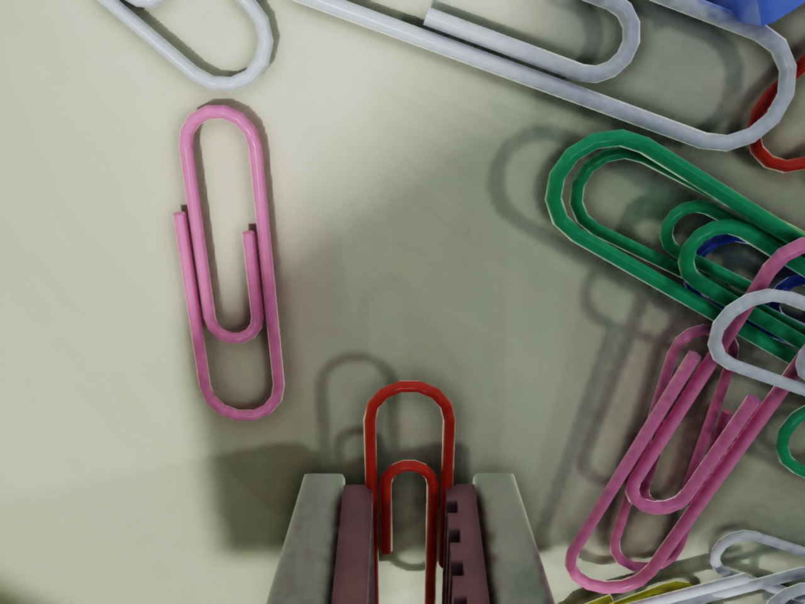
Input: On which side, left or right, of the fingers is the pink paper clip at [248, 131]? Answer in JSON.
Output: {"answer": "left"}
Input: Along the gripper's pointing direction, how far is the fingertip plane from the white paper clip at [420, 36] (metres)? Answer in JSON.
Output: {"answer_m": 0.006}
